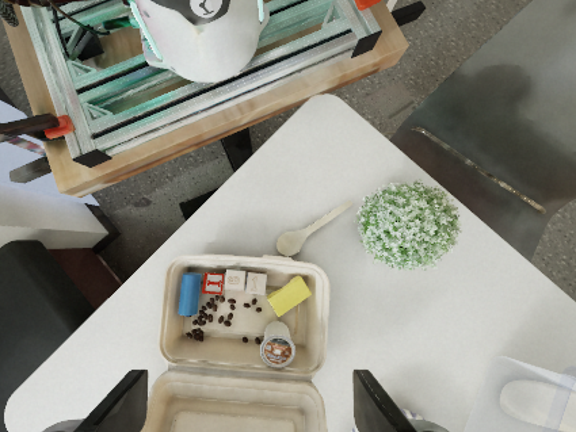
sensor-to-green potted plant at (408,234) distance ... 33.5 cm
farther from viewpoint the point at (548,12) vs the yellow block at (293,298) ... the point at (548,12)
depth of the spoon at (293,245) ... 43.7 cm
